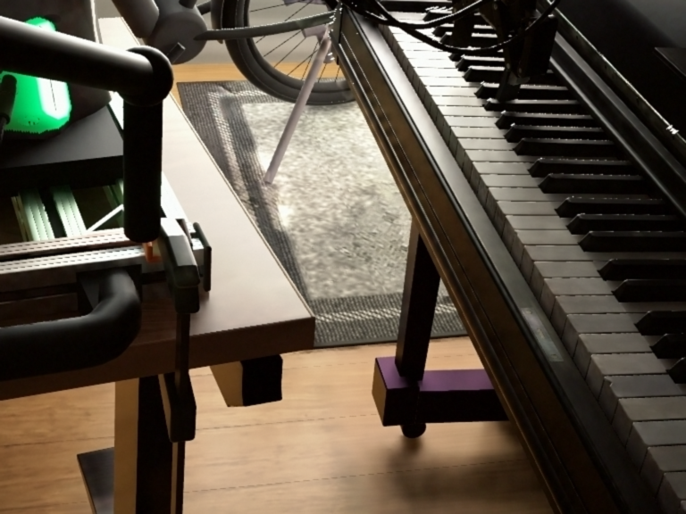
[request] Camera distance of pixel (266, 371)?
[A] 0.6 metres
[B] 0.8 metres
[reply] B
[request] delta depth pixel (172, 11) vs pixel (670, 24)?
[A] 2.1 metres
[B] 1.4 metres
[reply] B
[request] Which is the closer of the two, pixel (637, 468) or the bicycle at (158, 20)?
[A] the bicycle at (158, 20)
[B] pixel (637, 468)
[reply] B
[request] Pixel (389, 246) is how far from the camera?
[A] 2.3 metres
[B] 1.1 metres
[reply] A
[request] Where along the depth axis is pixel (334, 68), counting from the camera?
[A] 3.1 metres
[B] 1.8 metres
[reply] A
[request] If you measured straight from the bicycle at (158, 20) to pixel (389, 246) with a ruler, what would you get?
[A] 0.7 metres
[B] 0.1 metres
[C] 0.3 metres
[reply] A
